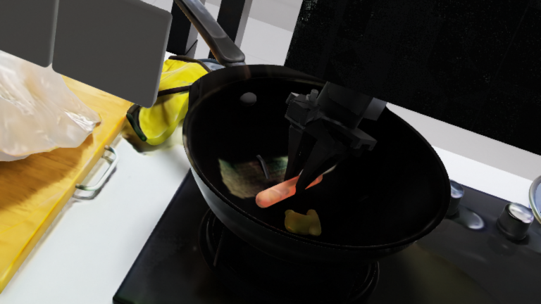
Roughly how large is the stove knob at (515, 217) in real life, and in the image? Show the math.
True span ≈ 5.2 cm
Edges: (506, 237), (522, 204)
Span in pixels = √((522 - 506)² + (237 - 204)²) = 37 px
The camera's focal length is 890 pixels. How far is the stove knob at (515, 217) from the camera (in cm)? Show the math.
Distance from the camera = focal length · true span / span in pixels = 890 · 5.2 / 37 = 125.1 cm
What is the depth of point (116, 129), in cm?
118.2
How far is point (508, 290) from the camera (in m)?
1.13
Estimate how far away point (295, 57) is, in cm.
69.8
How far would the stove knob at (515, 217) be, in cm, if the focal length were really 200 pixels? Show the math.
Distance from the camera = focal length · true span / span in pixels = 200 · 5.2 / 37 = 28.1 cm
